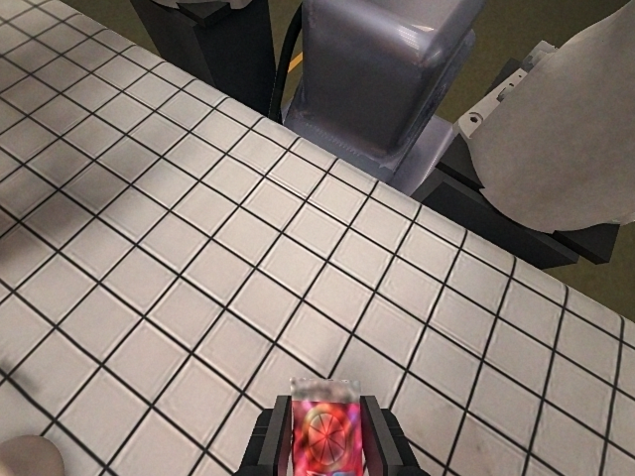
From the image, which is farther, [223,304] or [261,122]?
[261,122]

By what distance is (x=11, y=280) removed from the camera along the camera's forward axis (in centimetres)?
17.3

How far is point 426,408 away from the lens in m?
0.160

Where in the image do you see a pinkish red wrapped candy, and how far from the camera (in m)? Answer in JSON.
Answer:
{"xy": [314, 441], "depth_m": 0.100}

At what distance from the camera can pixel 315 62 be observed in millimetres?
336

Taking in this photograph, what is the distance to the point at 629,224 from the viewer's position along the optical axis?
1062 millimetres

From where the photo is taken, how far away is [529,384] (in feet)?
0.554

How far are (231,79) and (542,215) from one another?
17.97 inches

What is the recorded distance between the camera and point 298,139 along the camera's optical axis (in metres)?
0.231

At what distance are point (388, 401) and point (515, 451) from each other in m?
0.093

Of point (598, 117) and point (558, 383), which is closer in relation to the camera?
point (598, 117)

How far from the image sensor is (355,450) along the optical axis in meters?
0.101

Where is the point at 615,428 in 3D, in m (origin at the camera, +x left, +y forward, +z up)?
(-0.219, 0.162, -0.140)

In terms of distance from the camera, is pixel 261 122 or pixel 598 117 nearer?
pixel 598 117

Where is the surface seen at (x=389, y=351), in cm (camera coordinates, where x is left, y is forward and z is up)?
(-5.6, 17.1, -8.8)

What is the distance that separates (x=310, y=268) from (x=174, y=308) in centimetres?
11.1

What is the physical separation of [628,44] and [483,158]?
0.095 metres

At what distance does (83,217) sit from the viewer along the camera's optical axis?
0.192 metres
